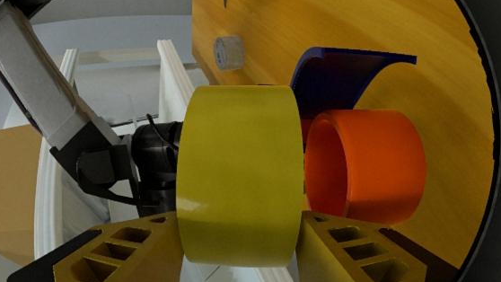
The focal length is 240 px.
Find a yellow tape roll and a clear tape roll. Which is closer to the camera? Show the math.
Yellow tape roll: at (239, 176), depth ~ 8.0 cm
Clear tape roll: at (233, 46), depth ~ 52.6 cm
Compare the depths: 8.0 < 52.6
Answer: yellow tape roll
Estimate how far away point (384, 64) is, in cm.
12.6
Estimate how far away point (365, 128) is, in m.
0.100
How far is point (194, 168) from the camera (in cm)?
8.2
